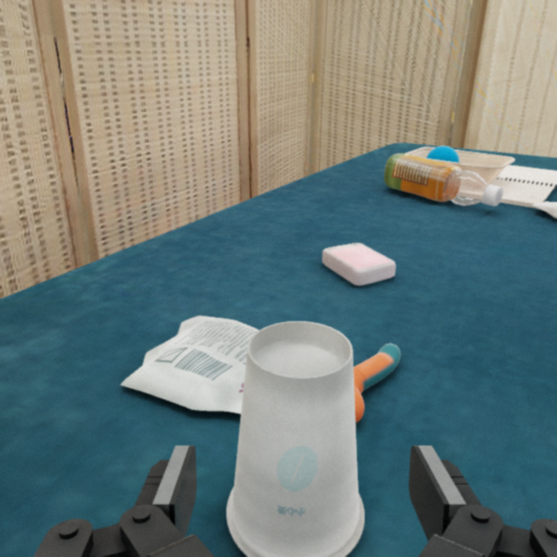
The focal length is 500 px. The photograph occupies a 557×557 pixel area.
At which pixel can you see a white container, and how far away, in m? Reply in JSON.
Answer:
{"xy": [309, 432], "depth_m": 0.223}

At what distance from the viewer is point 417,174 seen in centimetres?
85.4

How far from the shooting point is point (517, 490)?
11.67 inches

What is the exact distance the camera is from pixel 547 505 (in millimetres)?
287

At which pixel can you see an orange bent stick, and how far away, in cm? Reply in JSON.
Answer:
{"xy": [387, 359], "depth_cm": 39.4}

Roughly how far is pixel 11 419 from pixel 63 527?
0.826ft

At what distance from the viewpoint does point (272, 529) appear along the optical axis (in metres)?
0.24

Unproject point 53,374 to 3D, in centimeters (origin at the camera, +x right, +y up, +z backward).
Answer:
(-17.8, -7.6, -39.7)

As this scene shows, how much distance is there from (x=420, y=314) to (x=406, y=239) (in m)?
0.21

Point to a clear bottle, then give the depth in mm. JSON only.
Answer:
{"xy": [446, 180], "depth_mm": 821}

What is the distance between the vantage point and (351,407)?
0.24m

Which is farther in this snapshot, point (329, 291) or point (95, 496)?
point (329, 291)

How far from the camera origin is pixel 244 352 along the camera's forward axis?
1.272ft

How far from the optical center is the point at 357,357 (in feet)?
1.39

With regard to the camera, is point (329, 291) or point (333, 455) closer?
point (333, 455)

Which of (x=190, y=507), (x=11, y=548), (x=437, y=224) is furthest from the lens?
(x=437, y=224)

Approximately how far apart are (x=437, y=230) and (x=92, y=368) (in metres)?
0.52

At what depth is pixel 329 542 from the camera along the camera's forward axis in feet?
0.82

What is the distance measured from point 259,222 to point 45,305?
1.111 feet

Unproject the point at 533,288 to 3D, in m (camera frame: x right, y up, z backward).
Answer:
(0.280, -0.011, -0.548)
